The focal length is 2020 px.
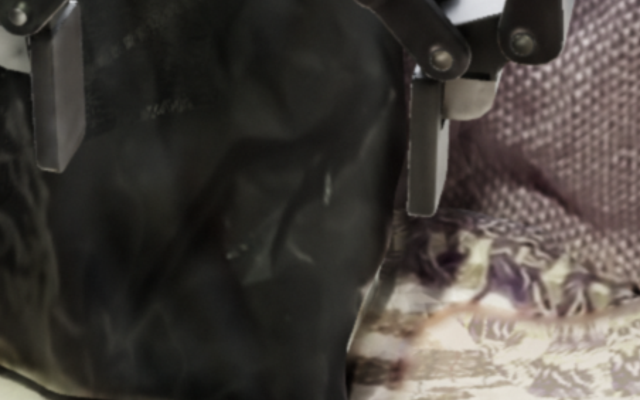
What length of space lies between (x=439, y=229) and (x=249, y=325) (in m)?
0.14

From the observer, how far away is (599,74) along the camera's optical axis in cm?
86.1

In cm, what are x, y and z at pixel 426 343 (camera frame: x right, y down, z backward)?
(4.5, 6.1, -86.0)

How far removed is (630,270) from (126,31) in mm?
249

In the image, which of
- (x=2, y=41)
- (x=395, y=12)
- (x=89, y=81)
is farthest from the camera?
(x=89, y=81)

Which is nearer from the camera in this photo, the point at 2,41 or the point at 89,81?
the point at 2,41

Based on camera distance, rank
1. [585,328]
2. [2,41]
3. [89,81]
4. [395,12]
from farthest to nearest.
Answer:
[585,328] → [89,81] → [2,41] → [395,12]

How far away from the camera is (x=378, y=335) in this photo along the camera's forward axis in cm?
86.5

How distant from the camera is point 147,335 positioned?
0.80 m

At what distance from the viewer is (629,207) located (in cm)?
87.2

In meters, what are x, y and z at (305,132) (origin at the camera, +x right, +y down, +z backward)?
(-0.006, -0.026, -0.792)

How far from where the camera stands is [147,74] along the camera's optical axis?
2.570 ft

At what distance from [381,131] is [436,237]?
0.344 feet

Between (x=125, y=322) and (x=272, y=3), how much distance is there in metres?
0.14

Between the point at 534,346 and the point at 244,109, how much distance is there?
0.17 m

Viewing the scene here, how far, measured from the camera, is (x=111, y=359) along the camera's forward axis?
807mm

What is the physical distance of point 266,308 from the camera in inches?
31.27

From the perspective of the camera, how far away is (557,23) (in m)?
0.44

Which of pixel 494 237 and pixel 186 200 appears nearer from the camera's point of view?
pixel 186 200

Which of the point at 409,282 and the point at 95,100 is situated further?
the point at 409,282

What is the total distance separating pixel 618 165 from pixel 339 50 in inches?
5.95

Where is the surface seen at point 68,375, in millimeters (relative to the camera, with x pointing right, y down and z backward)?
(-103, 71, -823)

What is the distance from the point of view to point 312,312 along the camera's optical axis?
0.80 m
